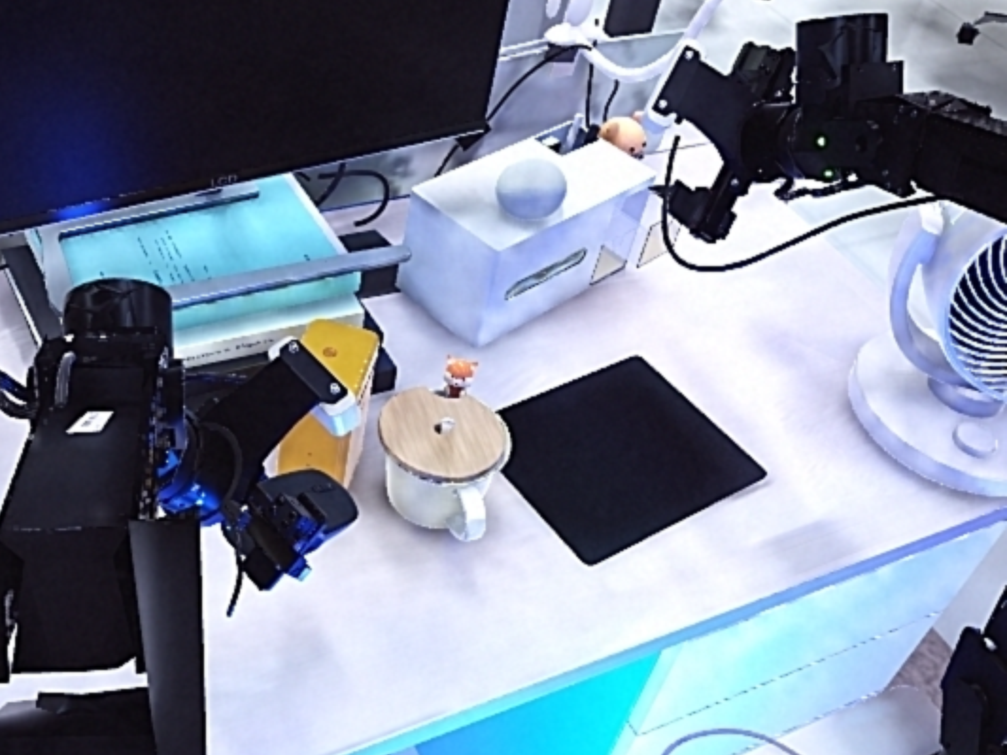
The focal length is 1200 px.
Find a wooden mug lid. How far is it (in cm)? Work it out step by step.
Location: (469, 455)
Endpoints: (378, 424), (504, 446)
Apparent size = √((504 - 378)² + (446 - 424)²) = 128 px
Actual size ≈ 10.1 cm
Depth = focal length × actual size / apparent size = 1200 × 10.1 / 128 = 94.7 cm
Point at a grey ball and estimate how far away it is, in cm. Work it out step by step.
Location: (543, 187)
Endpoints: (495, 188), (566, 188)
Apparent size = 566 - 495 = 71 px
Actual size ≈ 6.4 cm
Depth = focal length × actual size / apparent size = 1200 × 6.4 / 71 = 108.2 cm
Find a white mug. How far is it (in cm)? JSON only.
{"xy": [444, 503], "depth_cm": 94.2}
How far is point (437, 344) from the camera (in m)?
1.14
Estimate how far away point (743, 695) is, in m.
1.18
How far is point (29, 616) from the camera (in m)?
0.38
